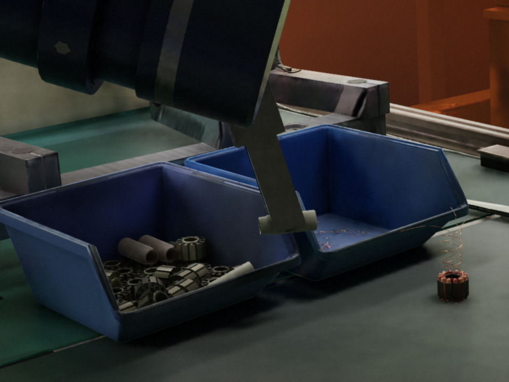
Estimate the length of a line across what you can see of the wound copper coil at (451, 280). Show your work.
True size ≈ 1.7 cm
Endpoints: (436, 281), (468, 280)
Size in the image = √((468 - 436)² + (281 - 280)²) = 32 px
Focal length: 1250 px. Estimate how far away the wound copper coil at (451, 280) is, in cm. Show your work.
Depth = focal length · true size / size in the image = 1250 · 1.7 / 32 = 66.4 cm
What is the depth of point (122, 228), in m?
0.768
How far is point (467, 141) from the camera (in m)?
1.003
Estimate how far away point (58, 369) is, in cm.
63.9
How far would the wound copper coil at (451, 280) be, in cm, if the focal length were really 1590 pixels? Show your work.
Depth = focal length · true size / size in the image = 1590 · 1.7 / 32 = 84.5 cm
